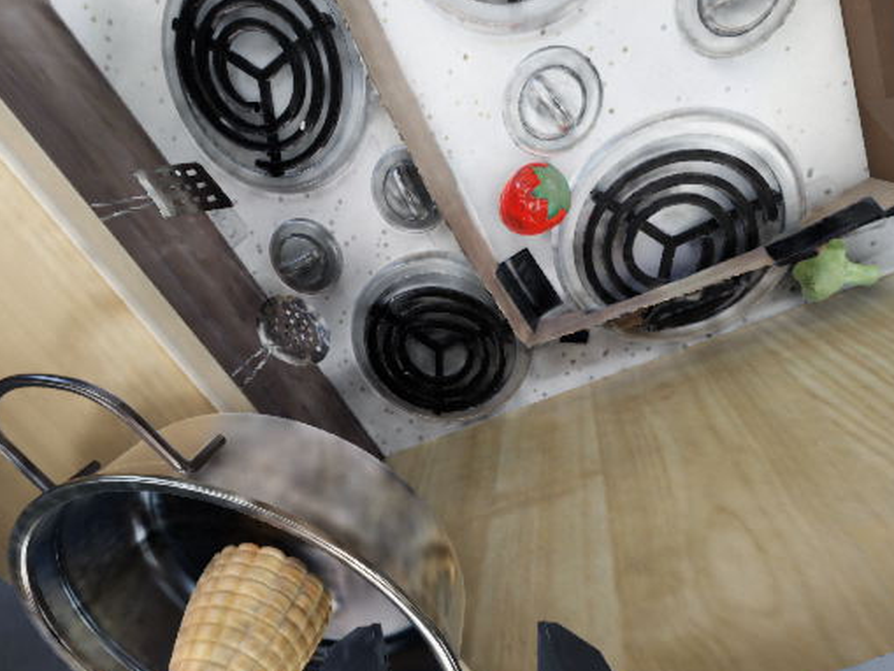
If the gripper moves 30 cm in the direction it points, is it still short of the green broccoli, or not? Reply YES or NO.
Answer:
NO
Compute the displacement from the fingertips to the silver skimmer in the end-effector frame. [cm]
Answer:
left by 8 / up by 0 / forward by 19
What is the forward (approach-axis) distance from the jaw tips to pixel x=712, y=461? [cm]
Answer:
13
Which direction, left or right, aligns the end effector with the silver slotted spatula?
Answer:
left
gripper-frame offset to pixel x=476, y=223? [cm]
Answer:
right by 2 / up by 8 / forward by 24
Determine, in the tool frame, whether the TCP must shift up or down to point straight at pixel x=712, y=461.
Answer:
down
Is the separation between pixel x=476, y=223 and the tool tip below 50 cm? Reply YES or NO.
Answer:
YES
